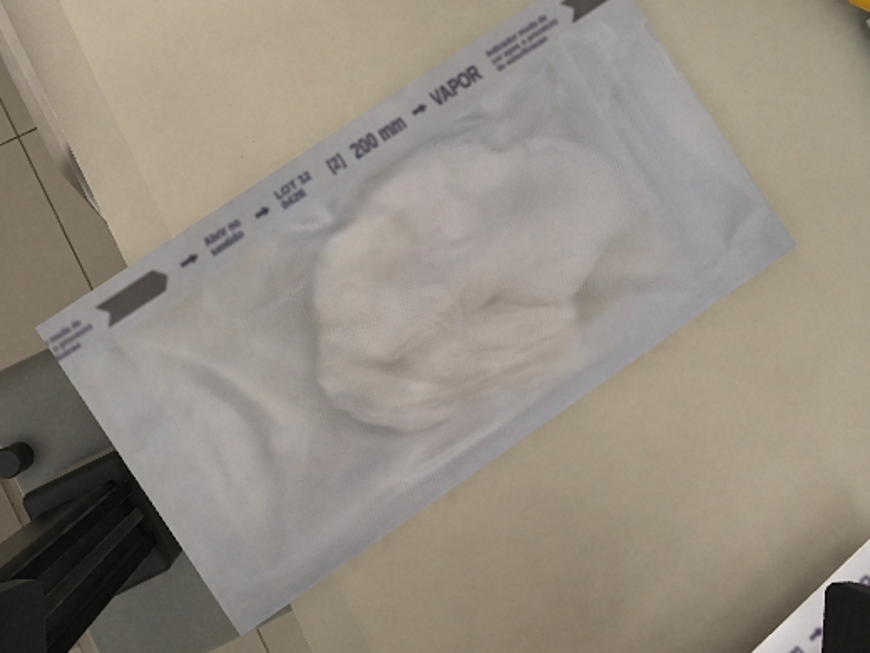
remaining stroke from the gripper tips to the white gauze pouch located at (596,169):
101 mm
Vertical end effector aim correction toward the white gauze pouch located at (596,169) (wrist cam):
up
L/R of the white gauze pouch located at (596,169) w.r.t. gripper:
right
finger alignment to the surface at (256,230):
45 mm left; 36 mm up
lateral and vertical TCP move to the surface at (648,344):
60 mm right; 5 mm up
the surface at (725,149) lateral side relative to the gripper:
right
